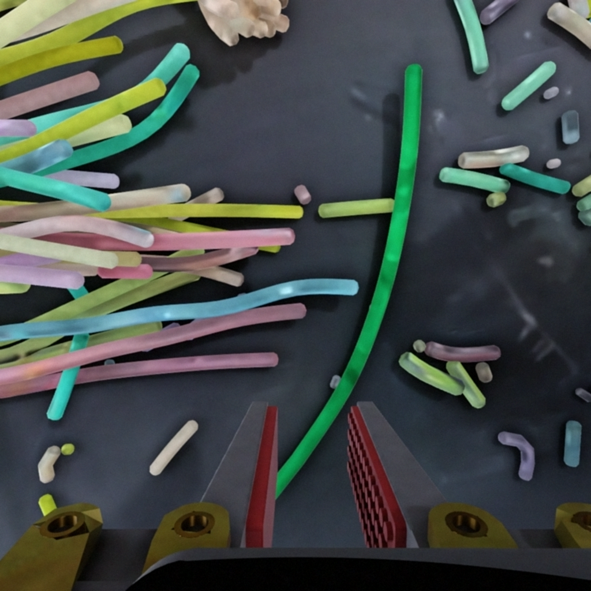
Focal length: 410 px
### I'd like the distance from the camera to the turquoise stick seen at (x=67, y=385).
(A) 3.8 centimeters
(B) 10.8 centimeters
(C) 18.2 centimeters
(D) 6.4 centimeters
(C) 18.2 centimeters

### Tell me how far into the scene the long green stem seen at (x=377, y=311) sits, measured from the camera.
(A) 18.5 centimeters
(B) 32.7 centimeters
(A) 18.5 centimeters

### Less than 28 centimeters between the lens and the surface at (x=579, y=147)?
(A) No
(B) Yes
(B) Yes

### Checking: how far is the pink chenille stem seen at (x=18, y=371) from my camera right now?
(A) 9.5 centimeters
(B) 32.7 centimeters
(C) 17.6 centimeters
(C) 17.6 centimeters

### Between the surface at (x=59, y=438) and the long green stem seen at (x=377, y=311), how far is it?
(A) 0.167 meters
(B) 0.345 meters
(A) 0.167 meters

